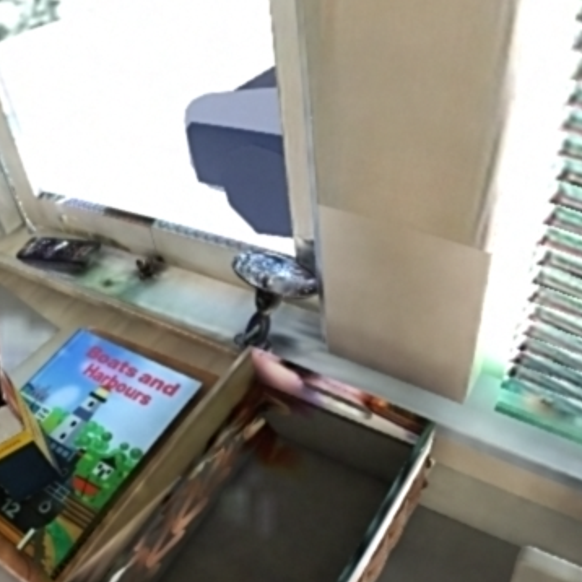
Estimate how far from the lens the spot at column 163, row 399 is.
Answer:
The camera is separated from the spot at column 163, row 399 by 613 mm.
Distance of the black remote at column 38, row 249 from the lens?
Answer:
From where the picture was taken, the black remote at column 38, row 249 is about 820 mm away.
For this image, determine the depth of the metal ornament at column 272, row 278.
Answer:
The camera sees the metal ornament at column 272, row 278 at a depth of 620 mm.
